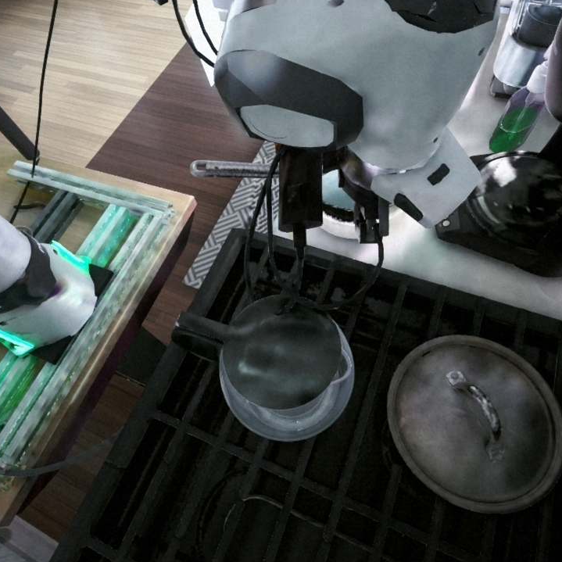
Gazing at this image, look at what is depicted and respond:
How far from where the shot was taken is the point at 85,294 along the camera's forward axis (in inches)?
24.05

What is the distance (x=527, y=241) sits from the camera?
0.53 meters

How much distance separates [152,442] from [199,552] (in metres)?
0.14

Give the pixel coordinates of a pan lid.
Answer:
[466, 433]

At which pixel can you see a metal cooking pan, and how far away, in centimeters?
(248,170), 56.5 centimeters

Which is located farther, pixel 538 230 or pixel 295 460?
pixel 538 230

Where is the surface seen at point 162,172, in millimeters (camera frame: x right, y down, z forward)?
(-607, -559, 1975)

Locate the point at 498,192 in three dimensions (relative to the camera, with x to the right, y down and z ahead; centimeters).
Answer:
(32.4, -13.2, 57.3)

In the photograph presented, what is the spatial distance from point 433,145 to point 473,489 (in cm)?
36.2

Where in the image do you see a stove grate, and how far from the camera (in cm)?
(425, 290), 53.2 cm

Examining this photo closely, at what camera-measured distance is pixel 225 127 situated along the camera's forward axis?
6.819 feet

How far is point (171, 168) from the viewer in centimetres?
198.1

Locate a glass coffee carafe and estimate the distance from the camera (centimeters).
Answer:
(309,427), 37.6 centimeters

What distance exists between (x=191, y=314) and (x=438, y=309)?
1.079 feet

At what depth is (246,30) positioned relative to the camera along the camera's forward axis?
24.0cm

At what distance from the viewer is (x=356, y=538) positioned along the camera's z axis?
45.7cm

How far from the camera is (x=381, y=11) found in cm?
19.8

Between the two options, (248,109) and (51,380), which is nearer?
(248,109)

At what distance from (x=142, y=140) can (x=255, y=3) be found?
82.17 inches

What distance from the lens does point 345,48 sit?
0.723 feet

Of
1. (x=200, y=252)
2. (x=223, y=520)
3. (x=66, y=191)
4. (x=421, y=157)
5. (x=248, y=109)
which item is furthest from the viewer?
(x=200, y=252)

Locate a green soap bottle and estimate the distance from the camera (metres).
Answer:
[505, 134], 0.622 metres
